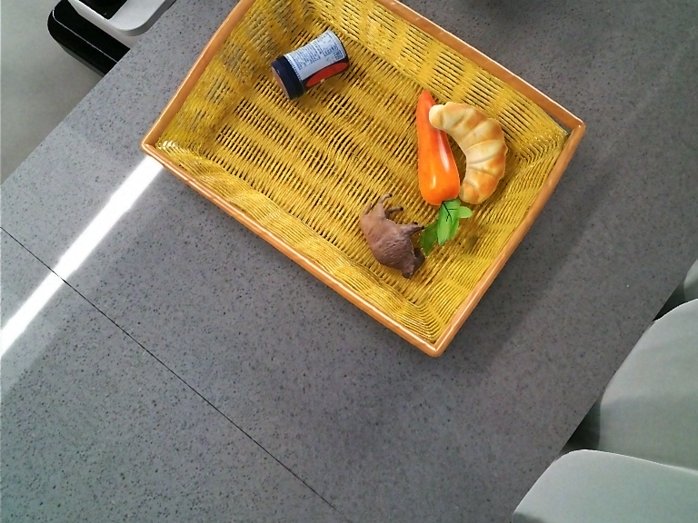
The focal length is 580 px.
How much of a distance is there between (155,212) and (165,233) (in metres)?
0.028

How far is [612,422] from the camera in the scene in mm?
569

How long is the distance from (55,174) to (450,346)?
0.487m

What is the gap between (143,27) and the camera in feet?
2.657

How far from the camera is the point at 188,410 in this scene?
0.605 meters

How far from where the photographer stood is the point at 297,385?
60.5cm

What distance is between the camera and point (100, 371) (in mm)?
619

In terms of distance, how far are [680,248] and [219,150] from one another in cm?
51.1

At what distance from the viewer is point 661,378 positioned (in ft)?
1.524

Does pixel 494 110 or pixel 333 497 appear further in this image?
pixel 494 110

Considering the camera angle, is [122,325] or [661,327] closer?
[661,327]

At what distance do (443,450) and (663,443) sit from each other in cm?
19.7

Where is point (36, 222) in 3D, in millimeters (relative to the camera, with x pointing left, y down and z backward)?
(354, -45, -662)

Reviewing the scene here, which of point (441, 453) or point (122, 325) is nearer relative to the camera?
point (441, 453)

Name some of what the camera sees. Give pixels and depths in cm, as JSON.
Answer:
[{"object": "orange toy carrot", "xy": [435, 143], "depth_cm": 61.5}, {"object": "yellow wicker basket", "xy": [450, 311], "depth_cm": 56.6}, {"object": "golden croissant", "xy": [457, 119], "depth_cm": 60.4}, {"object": "brown animal figurine", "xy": [397, 254], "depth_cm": 59.6}]

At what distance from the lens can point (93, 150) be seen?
0.679 metres

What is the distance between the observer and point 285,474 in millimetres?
585

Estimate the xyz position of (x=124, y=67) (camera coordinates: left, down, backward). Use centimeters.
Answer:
(27.0, -23.3, -70.2)
